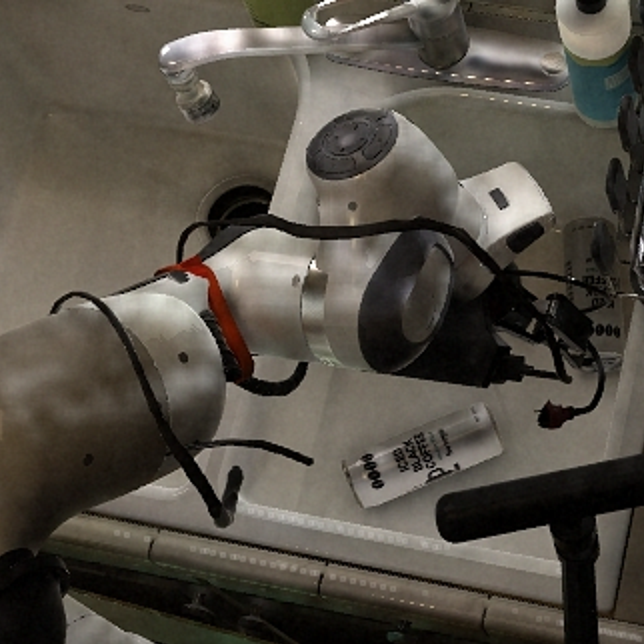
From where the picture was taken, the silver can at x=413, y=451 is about 1.46 metres away.
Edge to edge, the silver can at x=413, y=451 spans 0.06 metres.
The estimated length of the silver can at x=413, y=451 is 0.16 metres.
